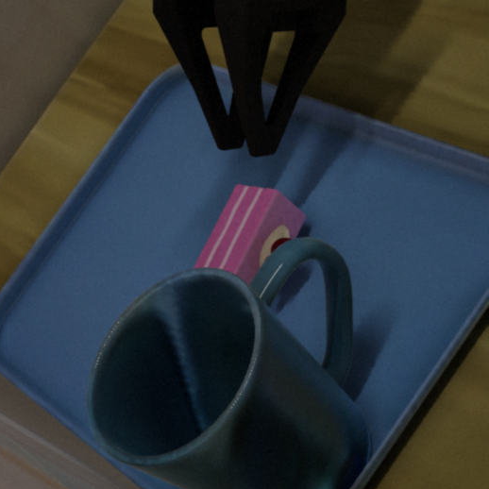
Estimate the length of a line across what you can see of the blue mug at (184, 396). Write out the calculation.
Physical size ≈ 11.6 cm
Edges: (86, 408), (345, 378)
Apparent size = sqrt((345 - 86)^2 + (408 - 378)^2) = 261 px
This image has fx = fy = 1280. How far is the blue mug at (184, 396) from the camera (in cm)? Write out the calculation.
Depth = focal length * physical size / apparent size = 1280 * 11.6 / 261 = 56.9 cm
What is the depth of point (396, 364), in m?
0.565
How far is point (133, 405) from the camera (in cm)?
53.9
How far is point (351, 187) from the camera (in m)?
0.635
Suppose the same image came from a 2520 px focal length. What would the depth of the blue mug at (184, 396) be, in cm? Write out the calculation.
Depth = focal length * physical size / apparent size = 2520 * 11.6 / 261 = 112.0 cm
